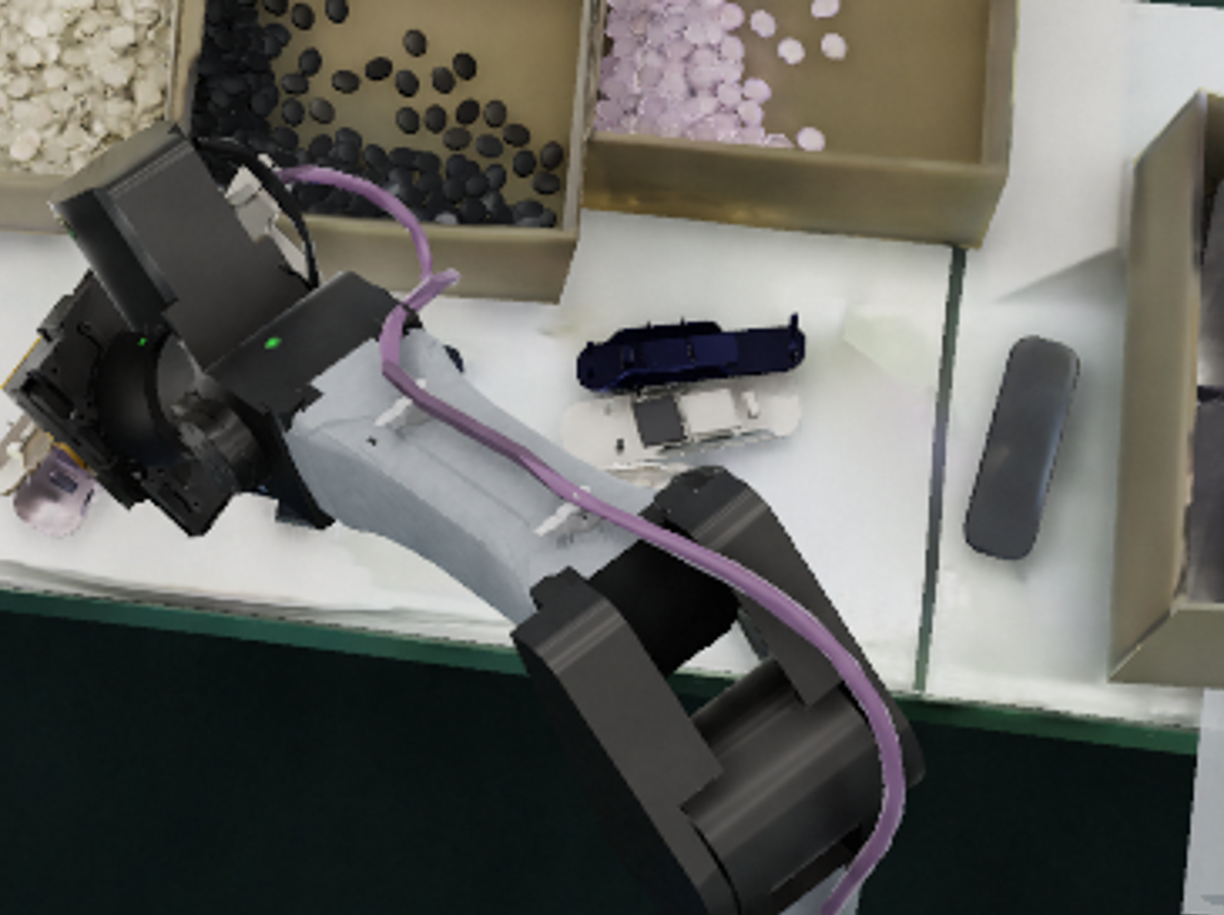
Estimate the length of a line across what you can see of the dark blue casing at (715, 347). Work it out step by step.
Physical span ≈ 9.7 cm
Edges: (577, 362), (804, 339)
Span in pixels = √((804 − 577)² + (362 − 339)²) = 228 px
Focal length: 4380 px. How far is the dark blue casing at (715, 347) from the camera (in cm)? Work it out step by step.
Distance from the camera = focal length × physical span ÷ span in pixels = 4380 × 9.7 ÷ 228 = 186.3 cm
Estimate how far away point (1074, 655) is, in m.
1.855
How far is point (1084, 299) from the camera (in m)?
1.898
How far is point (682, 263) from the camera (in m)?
1.900
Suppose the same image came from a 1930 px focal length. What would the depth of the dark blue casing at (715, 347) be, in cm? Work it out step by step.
Distance from the camera = focal length × physical span ÷ span in pixels = 1930 × 9.7 ÷ 228 = 82.1 cm
